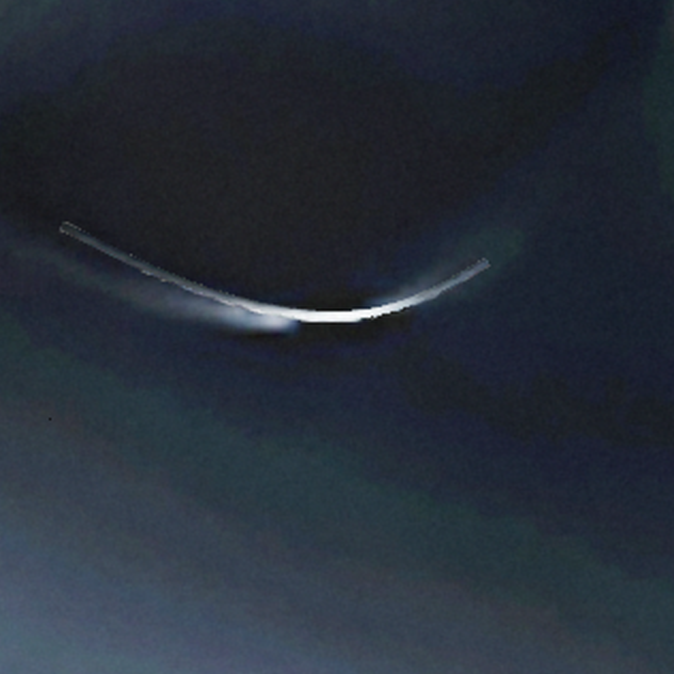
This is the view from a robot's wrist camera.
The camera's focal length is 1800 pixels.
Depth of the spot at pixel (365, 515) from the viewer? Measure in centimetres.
about 19.8 centimetres

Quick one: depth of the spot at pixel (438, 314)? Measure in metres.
about 0.203 metres

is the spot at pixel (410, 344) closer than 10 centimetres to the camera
no

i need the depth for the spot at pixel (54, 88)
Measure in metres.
about 0.214 metres

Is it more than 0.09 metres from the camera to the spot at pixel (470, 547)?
yes

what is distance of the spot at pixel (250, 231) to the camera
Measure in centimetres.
about 20.7 centimetres

